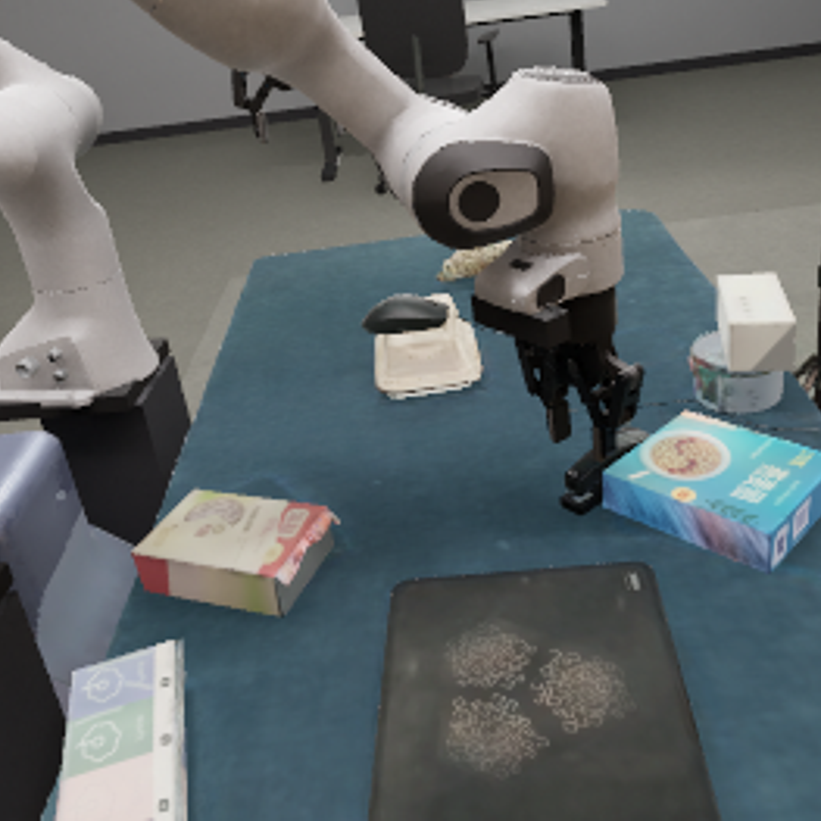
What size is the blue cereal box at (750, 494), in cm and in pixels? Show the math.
Actual span ≈ 17.4 cm
Endpoints: (634, 447), (817, 521)
Apparent span = √((817 - 634)² + (521 - 447)²) = 197 px
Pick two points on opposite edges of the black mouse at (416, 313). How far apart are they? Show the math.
Actual span ≈ 9.9 cm
Endpoints: (368, 313), (448, 313)
Apparent span = 448 - 368 = 80 px
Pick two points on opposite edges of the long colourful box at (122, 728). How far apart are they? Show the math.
Actual span ≈ 8.2 cm
Endpoints: (66, 728), (184, 728)
Apparent span = 184 - 66 = 118 px
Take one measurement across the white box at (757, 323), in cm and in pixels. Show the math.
Actual span ≈ 8.2 cm
Endpoints: (717, 323), (796, 323)
Apparent span = 796 - 717 = 79 px
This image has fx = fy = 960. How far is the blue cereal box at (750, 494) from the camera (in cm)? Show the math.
Depth = focal length · actual span / apparent span = 960 · 17.4 / 197 = 84.8 cm
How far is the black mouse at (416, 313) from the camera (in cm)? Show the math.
Depth = focal length · actual span / apparent span = 960 · 9.9 / 80 = 118.8 cm
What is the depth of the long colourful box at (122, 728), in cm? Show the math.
Depth = focal length · actual span / apparent span = 960 · 8.2 / 118 = 66.7 cm
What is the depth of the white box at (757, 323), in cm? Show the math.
Depth = focal length · actual span / apparent span = 960 · 8.2 / 79 = 99.6 cm
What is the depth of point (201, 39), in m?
0.653
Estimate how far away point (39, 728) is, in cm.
92.4
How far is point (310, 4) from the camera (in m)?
0.679
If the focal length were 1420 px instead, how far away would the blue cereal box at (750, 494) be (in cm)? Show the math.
Depth = focal length · actual span / apparent span = 1420 · 17.4 / 197 = 125.4 cm
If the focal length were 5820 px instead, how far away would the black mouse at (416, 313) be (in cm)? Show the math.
Depth = focal length · actual span / apparent span = 5820 · 9.9 / 80 = 720.2 cm
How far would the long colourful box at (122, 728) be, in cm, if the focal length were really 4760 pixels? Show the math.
Depth = focal length · actual span / apparent span = 4760 · 8.2 / 118 = 330.8 cm
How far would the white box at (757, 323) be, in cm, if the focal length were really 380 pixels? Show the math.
Depth = focal length · actual span / apparent span = 380 · 8.2 / 79 = 39.4 cm
